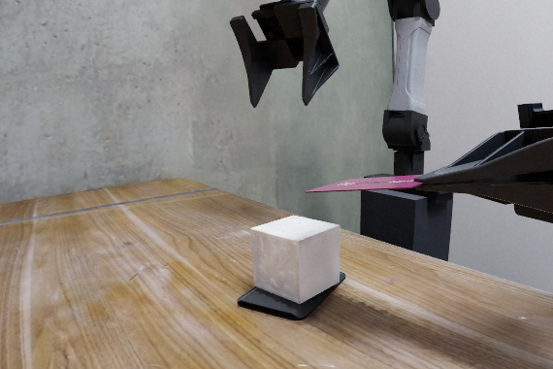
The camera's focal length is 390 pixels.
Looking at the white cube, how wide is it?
approximately 7.4 cm
